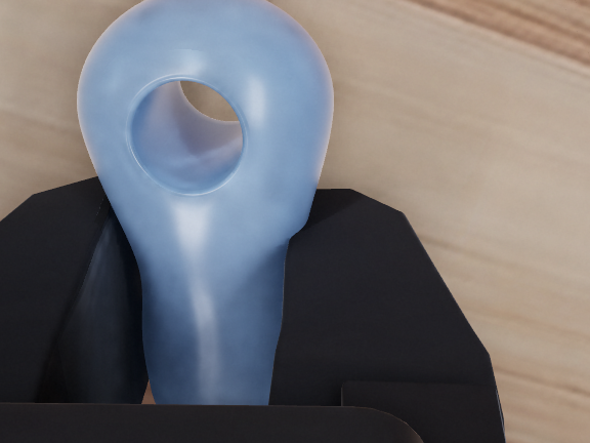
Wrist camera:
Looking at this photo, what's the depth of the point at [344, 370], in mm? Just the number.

64

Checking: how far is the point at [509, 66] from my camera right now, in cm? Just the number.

11.5

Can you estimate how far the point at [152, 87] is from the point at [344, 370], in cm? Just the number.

2.9

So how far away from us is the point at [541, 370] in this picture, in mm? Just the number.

138

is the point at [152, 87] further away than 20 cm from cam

Nope

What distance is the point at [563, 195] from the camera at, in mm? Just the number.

124

